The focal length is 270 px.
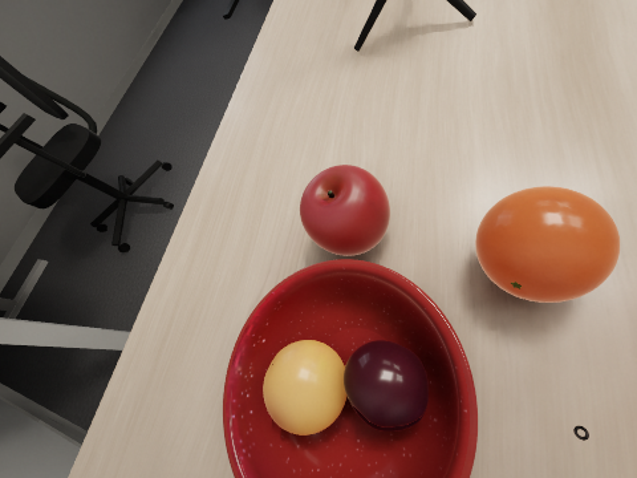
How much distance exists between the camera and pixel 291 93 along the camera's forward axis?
408mm

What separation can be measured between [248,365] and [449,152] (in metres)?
0.26

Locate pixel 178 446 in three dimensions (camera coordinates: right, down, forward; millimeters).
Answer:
(-124, 188, 258)

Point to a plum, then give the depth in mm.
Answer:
[394, 402], 150 mm

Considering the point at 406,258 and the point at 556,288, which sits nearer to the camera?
the point at 556,288

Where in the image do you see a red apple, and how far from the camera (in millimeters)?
(347, 215), 196 millimeters

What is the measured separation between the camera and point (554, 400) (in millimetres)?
158

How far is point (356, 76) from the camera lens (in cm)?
36.2

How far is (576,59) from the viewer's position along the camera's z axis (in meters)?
0.24

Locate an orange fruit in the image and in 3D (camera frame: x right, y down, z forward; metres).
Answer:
(550, 230), at (0.122, -0.004, 0.134)

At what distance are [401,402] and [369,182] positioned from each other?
14.5 centimetres

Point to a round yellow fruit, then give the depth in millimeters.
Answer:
[311,379], 173 millimeters

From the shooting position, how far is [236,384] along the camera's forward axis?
201mm

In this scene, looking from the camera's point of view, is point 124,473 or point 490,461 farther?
point 124,473

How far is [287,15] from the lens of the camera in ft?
1.69

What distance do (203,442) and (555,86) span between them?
0.45 meters

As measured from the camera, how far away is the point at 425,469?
0.16m

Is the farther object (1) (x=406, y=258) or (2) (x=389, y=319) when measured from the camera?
(1) (x=406, y=258)

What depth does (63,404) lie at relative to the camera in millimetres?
1448

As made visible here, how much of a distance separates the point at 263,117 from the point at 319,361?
35.8cm

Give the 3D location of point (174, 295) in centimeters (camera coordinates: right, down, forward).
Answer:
(-16.8, 6.7, 34.0)
